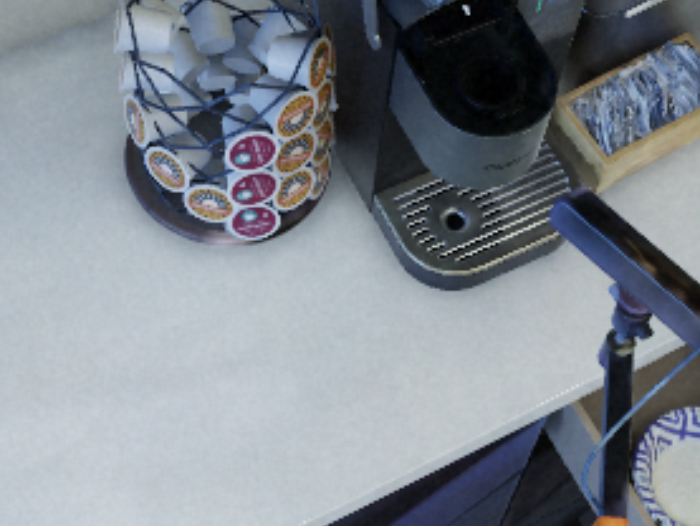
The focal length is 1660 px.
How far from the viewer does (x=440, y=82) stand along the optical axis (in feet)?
4.67

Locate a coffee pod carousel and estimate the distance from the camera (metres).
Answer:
(152,44), 1.473 metres

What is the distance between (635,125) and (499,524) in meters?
0.55

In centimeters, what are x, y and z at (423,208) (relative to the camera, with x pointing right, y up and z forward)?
(7.3, 5.4, 164.0)

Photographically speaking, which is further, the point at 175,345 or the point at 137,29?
the point at 175,345

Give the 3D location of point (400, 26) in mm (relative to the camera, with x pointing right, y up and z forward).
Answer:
(42, 199, 1390)

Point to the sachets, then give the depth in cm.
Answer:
(643, 99), 167.9 cm

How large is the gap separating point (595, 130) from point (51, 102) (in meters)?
0.56

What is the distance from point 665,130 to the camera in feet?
5.50

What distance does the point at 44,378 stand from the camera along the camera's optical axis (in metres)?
1.58

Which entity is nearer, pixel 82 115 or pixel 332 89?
pixel 332 89

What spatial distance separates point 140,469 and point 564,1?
0.58m

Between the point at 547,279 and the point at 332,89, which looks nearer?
the point at 332,89

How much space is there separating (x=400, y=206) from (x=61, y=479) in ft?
1.36

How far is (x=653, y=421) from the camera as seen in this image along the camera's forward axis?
1.79 m

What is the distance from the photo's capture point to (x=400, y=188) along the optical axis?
1.65 meters

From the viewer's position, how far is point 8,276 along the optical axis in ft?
5.34

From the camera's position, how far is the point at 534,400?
1.60m

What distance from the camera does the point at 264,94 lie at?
148.5 centimetres
